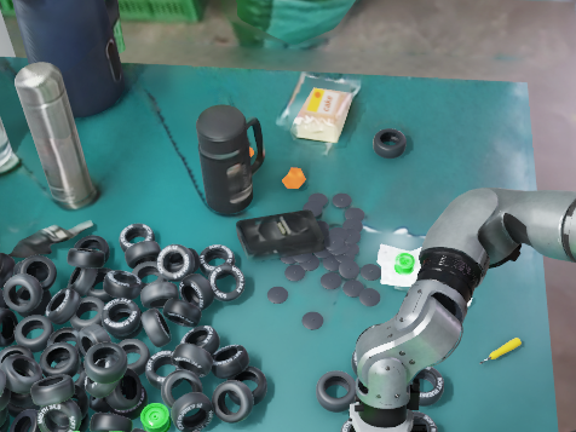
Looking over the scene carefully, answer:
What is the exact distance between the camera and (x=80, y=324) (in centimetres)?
111.6

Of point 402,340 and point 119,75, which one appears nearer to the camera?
point 402,340

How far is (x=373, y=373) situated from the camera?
83.8 cm

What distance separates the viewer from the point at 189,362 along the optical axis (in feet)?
3.400

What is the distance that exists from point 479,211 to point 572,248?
0.353 ft

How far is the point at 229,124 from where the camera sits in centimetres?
116.2

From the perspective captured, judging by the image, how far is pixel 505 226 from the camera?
879mm

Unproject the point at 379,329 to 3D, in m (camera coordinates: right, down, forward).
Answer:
(0.090, 0.112, 0.861)

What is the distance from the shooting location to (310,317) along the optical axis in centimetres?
113.7

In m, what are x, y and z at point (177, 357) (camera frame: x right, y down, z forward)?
(-0.132, 0.170, 1.039)

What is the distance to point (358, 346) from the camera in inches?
34.02

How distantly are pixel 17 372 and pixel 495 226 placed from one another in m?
0.588

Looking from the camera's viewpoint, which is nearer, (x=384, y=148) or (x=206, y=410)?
(x=206, y=410)

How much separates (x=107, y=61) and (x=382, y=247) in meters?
0.528

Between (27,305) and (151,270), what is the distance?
174 millimetres

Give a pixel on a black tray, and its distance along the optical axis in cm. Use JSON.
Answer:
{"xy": [272, 241], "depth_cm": 120.7}

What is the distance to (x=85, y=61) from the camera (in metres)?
1.331

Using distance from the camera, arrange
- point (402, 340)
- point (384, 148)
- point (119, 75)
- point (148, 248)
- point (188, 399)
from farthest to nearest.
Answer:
1. point (119, 75)
2. point (384, 148)
3. point (148, 248)
4. point (188, 399)
5. point (402, 340)
